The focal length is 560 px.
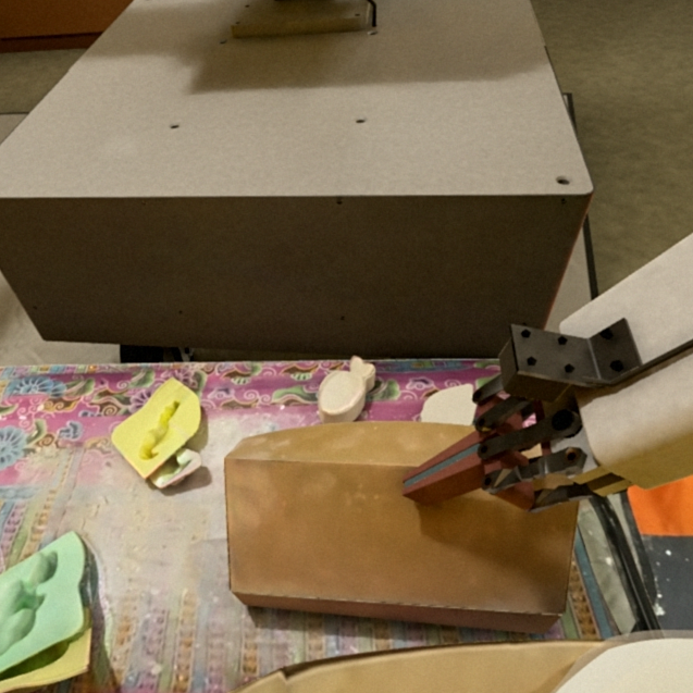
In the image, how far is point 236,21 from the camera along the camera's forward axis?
0.714m

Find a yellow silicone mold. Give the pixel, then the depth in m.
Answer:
(145, 450), 0.501 m

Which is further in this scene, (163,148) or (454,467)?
(163,148)

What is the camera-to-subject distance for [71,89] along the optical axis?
2.094 ft

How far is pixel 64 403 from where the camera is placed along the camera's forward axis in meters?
0.552

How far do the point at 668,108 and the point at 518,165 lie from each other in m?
1.087

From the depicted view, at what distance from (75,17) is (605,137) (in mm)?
1578

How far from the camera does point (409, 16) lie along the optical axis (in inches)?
28.63

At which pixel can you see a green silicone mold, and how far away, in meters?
[49, 578], 0.421 meters

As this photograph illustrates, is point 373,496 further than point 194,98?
No

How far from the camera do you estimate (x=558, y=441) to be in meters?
0.264

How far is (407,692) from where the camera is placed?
27.2cm

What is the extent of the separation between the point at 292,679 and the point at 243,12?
0.764 meters

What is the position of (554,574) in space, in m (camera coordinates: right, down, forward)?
(0.129, 0.144, 0.363)

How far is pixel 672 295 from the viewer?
9.48 inches

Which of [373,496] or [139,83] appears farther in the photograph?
[139,83]

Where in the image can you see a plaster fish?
(350, 396)

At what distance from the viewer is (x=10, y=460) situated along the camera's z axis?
1.652 feet

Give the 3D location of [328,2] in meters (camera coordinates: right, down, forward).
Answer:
(-0.028, -0.436, 0.737)

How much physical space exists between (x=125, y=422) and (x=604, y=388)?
0.435 m
